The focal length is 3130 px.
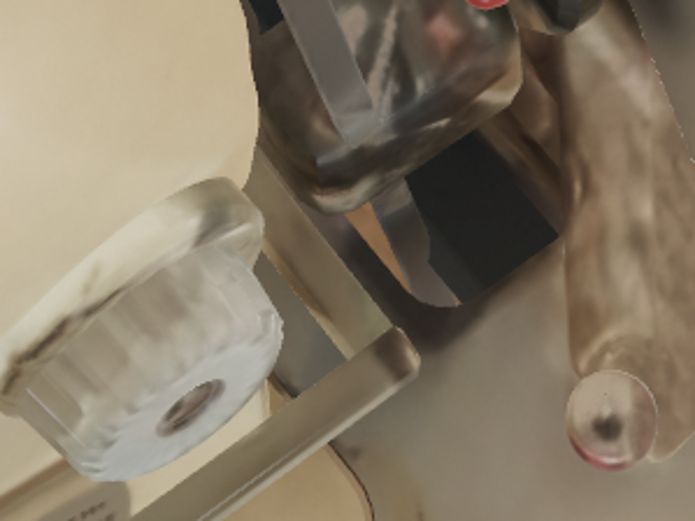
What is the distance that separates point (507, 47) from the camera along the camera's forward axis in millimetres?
632

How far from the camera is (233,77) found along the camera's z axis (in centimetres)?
48.3

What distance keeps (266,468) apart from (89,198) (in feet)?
0.41

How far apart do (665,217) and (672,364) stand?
0.03 metres

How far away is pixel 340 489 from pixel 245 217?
150 millimetres

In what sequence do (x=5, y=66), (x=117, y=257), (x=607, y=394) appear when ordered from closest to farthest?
(x=5, y=66) → (x=117, y=257) → (x=607, y=394)

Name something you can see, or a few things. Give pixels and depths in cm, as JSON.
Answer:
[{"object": "sewing machine stitch dial", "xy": [189, 317], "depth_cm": 49.7}]

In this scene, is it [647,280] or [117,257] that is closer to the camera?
[117,257]

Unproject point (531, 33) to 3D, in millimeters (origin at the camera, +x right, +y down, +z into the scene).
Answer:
(40, -49, 680)

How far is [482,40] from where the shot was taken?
62.9 centimetres

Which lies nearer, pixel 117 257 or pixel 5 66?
pixel 5 66

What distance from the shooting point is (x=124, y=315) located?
497 mm

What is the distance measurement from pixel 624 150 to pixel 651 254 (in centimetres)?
2.5

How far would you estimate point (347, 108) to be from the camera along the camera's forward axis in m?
0.60

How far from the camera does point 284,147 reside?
0.62m

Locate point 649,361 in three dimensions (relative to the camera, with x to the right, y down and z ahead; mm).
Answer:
(63, 21, 651)

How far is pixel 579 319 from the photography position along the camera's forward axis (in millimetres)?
654

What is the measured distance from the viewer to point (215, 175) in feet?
1.67
